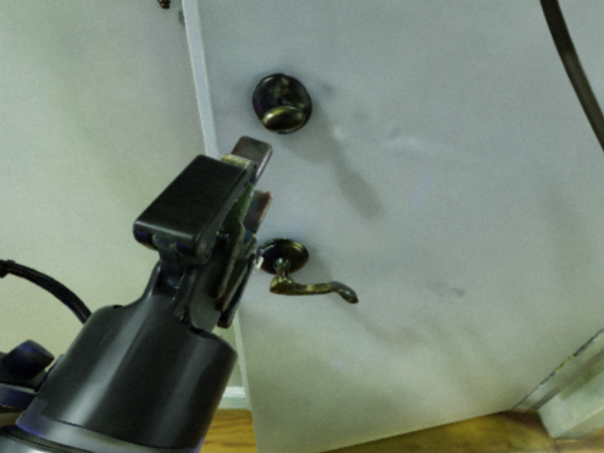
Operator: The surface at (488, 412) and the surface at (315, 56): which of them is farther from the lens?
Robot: The surface at (488, 412).
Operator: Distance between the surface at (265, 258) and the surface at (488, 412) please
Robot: 1.184 m.
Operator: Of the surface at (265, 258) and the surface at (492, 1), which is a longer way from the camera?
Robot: The surface at (265, 258).
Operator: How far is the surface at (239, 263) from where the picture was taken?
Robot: 0.238 m.
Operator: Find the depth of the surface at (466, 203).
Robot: 0.415 m.
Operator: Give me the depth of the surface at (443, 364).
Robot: 0.759 m.
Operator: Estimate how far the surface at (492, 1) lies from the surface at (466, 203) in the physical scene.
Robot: 0.232 m.
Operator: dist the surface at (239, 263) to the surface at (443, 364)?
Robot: 0.720 m.
